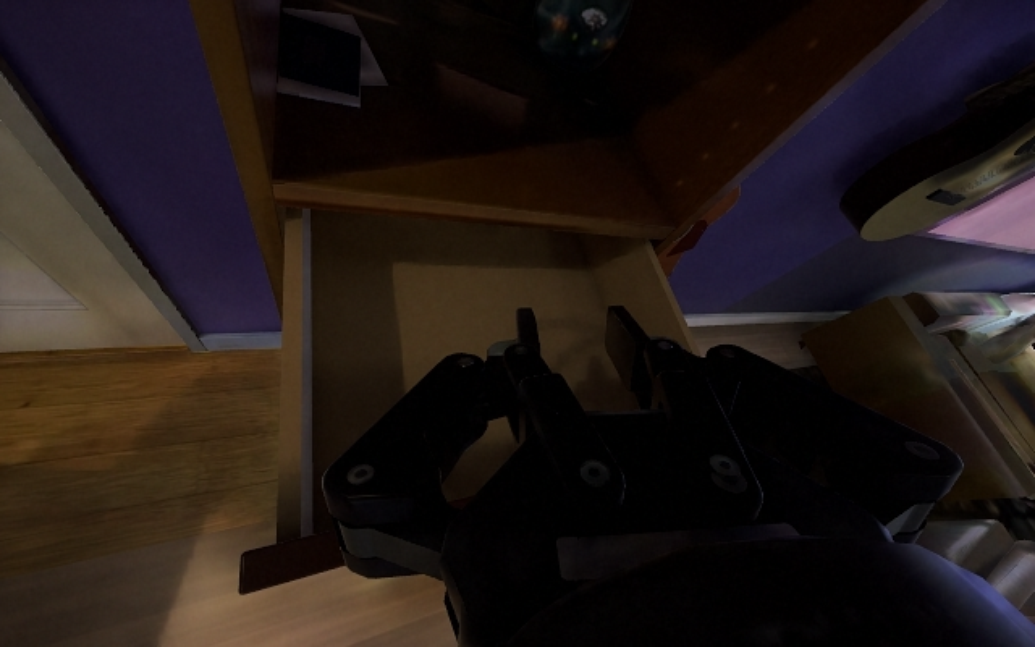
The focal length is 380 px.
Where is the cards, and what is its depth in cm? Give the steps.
Pixel: (321, 42)
Edges: (281, 53), (376, 62)
Size in the image = √((376 - 281)² + (62 - 53)²) = 95 px
Actual size ≈ 6.9 cm
Distance from the camera = focal length × actual size / size in the image = 380 × 6.9 / 95 = 27.6 cm
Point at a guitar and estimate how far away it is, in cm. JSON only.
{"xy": [974, 159], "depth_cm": 82.2}
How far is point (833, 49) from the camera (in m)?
0.25
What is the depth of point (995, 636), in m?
0.03
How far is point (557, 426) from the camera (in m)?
0.08
